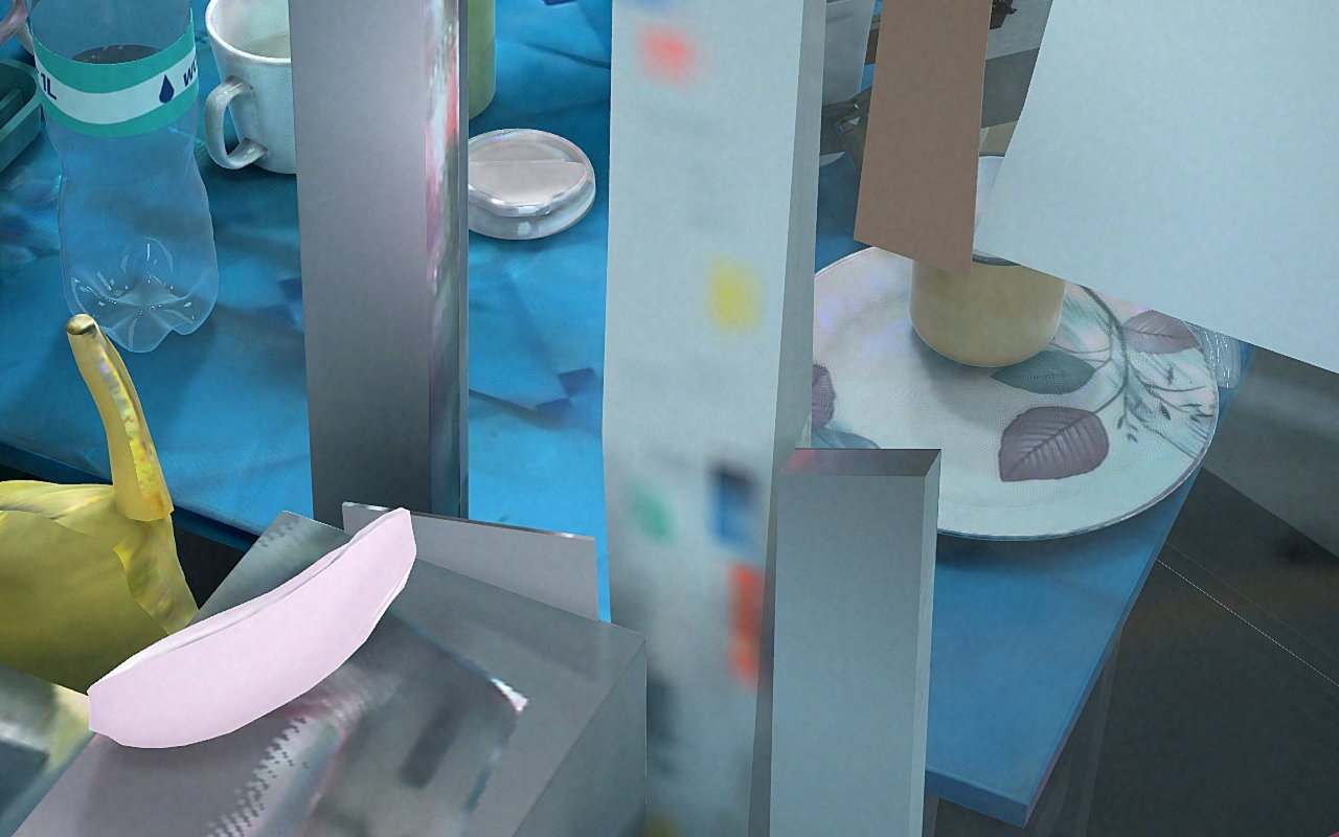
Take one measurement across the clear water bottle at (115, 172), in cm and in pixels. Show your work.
Actual span ≈ 6.7 cm
Edge pixels: (60, 178), (196, 165)
Apparent span = √((196 - 60)² + (178 - 165)²) = 137 px
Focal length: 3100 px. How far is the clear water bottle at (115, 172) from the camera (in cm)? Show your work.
Distance from the camera = focal length × actual span / apparent span = 3100 × 6.7 / 137 = 151.6 cm
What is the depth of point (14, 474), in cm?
240.5
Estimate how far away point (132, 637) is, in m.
1.319
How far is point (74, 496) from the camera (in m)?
1.286
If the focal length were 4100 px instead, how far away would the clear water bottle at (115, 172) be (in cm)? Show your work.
Distance from the camera = focal length × actual span / apparent span = 4100 × 6.7 / 137 = 200.5 cm
